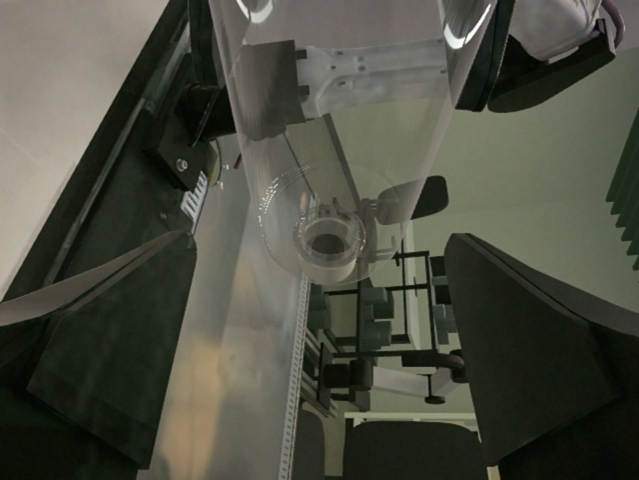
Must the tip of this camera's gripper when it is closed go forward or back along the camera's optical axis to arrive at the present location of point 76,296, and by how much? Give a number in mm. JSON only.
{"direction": "back", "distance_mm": 51}

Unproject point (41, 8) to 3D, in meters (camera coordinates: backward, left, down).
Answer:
(-0.350, 0.230, -0.191)

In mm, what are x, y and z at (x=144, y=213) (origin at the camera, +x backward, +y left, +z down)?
(-442, 183, -28)

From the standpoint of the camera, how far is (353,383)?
906mm

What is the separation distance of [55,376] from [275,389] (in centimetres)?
66.1

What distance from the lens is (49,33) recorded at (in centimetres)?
35.5

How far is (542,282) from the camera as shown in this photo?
96 millimetres

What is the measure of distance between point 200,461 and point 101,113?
15.26 inches

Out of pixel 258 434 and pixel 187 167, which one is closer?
pixel 187 167

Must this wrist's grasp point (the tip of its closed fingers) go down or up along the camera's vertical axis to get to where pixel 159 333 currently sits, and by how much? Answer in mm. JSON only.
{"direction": "down", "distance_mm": 35}

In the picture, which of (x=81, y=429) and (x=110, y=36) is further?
(x=110, y=36)

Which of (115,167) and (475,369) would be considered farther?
(115,167)

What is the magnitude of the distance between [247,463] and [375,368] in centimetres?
42.2

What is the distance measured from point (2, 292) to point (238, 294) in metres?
0.336

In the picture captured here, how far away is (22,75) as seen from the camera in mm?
327

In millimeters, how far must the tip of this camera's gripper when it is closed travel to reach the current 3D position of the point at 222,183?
482

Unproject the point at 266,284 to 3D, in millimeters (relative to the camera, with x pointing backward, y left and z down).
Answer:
(-708, 89, 74)

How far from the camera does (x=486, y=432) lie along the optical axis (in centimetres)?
11.5

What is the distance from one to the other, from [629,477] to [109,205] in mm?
418

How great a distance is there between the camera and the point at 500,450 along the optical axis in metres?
0.107

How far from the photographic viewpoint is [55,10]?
0.363 meters

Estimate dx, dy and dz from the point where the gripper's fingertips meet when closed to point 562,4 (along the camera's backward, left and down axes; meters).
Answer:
(-0.187, -0.186, -0.171)

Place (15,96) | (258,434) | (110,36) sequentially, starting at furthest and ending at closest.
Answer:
(258,434), (110,36), (15,96)

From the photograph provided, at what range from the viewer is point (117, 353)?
3.75 inches

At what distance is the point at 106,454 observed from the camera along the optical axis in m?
0.097

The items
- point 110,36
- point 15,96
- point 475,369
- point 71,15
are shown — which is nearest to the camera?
point 475,369

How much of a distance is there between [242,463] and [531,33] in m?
0.593
